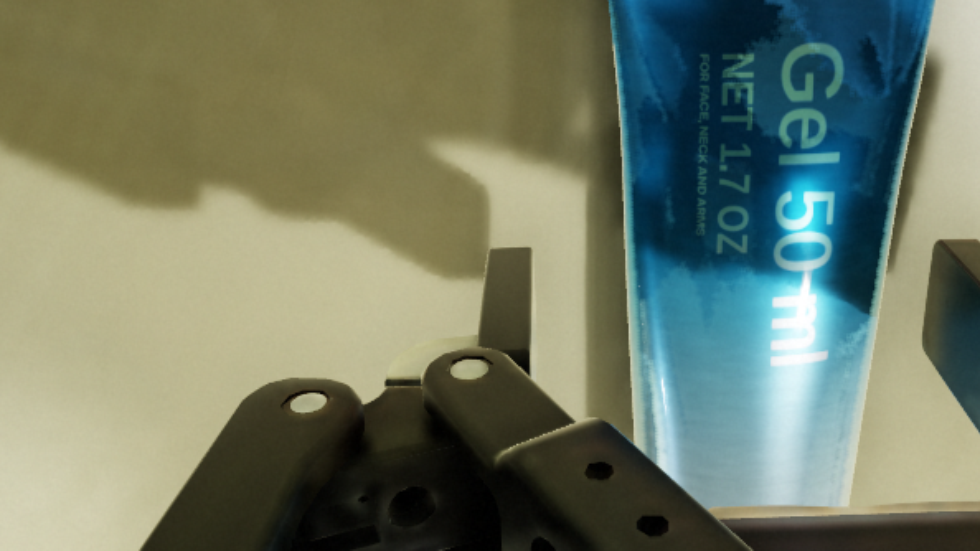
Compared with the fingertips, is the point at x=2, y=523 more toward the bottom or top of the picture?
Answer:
bottom
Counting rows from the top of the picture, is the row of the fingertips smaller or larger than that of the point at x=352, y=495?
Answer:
smaller
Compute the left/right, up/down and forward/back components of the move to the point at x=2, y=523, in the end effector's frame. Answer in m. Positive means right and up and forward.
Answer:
(-0.148, -0.064, 0.019)
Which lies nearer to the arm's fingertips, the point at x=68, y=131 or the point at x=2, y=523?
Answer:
point at x=68, y=131
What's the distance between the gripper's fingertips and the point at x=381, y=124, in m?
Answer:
0.065
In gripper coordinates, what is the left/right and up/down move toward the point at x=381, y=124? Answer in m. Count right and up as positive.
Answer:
(-0.059, 0.028)
